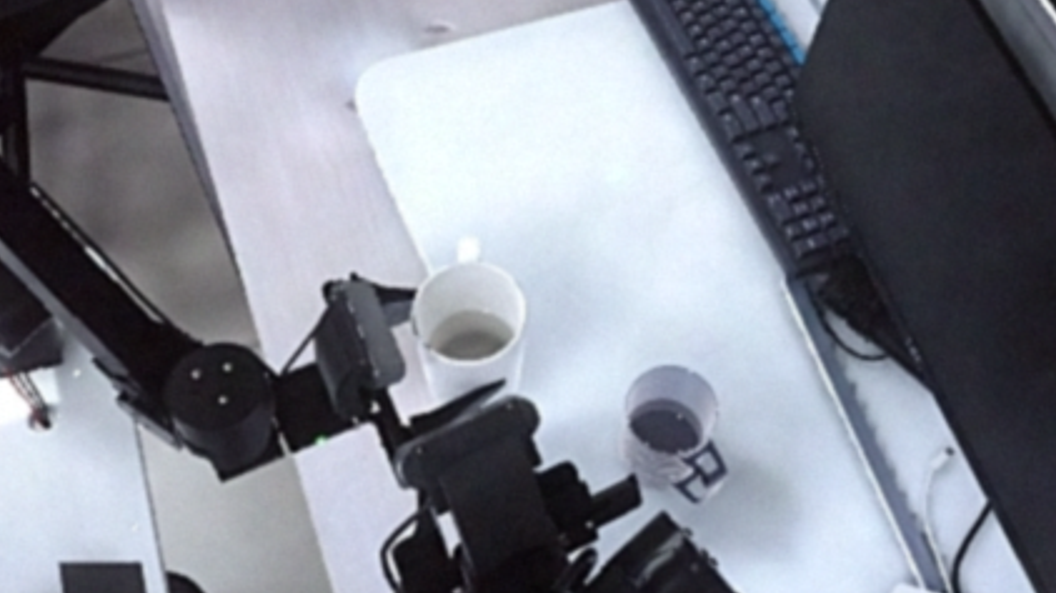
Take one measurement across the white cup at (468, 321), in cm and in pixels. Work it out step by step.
Real size ≈ 8.4 cm
Endpoints: (412, 321), (525, 321)
Size in pixels = 525 - 412 = 113 px
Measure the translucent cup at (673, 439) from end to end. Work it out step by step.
Real size ≈ 10.6 cm
Endpoints: (673, 365), (673, 487)
Size in pixels = 487 - 365 = 122 px
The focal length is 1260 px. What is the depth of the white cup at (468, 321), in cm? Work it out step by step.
Depth = focal length * real size / size in pixels = 1260 * 8.4 / 113 = 93.7 cm
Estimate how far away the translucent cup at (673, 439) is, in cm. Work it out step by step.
Depth = focal length * real size / size in pixels = 1260 * 10.6 / 122 = 109.5 cm
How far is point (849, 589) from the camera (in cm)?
105.4
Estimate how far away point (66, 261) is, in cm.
82.1
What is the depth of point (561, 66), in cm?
130.4
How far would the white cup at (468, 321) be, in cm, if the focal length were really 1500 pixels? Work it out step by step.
Depth = focal length * real size / size in pixels = 1500 * 8.4 / 113 = 111.5 cm
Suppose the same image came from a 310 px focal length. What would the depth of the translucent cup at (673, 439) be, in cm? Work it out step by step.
Depth = focal length * real size / size in pixels = 310 * 10.6 / 122 = 26.9 cm
